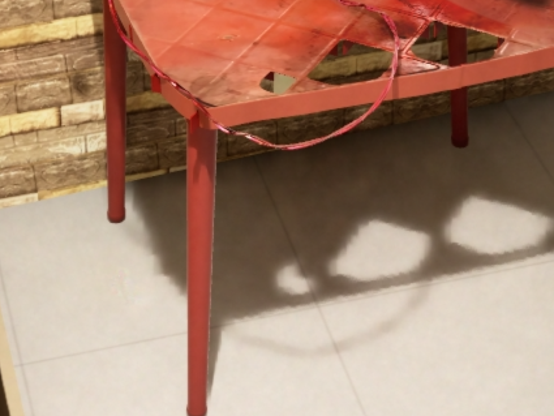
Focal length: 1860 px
1. Estimate the distance that separates the red twisted wire located at <197, 103> and the surface at <529, 209>. Use m.
1.19m.
2. I'd like to know the distance between the surface at <544, 188> and the surface at <18, 244>. Use m.
1.13m.
3. Would the surface at <153, 80> be more than 7m from the camera in this shot? Write 1 for yes and 0 for no.
0
4. What's the depth of the red twisted wire located at <197, 103> in this frame, in m?
2.99m.
5. For this image, determine the depth of the surface at <529, 209>. Use m.
3.97m.
6. Give me the range from the camera to the surface at <402, 239>. Use m.
3.90m.
7. What distance separates the surface at <153, 80> from the surface at <402, 239>, in m?
0.97m.
8. I'd like to know the distance between the surface at <515, 337> and the surface at <215, 401>. Use m.
0.61m.
